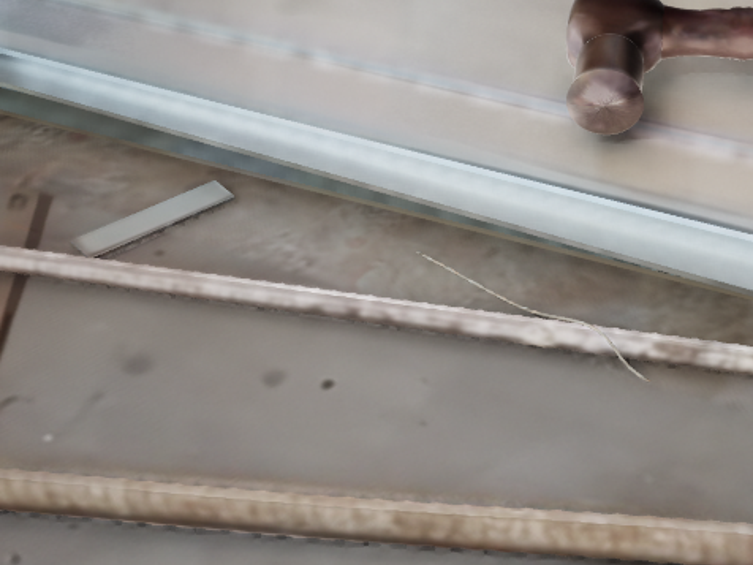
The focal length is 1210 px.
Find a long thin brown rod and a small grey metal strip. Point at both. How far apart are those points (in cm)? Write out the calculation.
Long thin brown rod: pixel (628, 540), depth ≈ 48.1 cm
Small grey metal strip: pixel (111, 242), depth ≈ 65.8 cm
Offset in the image plane ≈ 29.6 cm
Depth offset = 65.8 - 48.1 = 17.7 cm
Total distance = √(offset in the image plane² + depth offset²) = √(29.6² + 17.7²) = 34.5 cm
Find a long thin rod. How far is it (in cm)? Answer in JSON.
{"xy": [51, 269], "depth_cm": 63.4}
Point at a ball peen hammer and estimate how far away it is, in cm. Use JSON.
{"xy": [608, 30], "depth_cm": 55.7}
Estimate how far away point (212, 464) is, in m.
0.544
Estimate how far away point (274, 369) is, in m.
0.586
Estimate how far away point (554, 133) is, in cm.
57.0
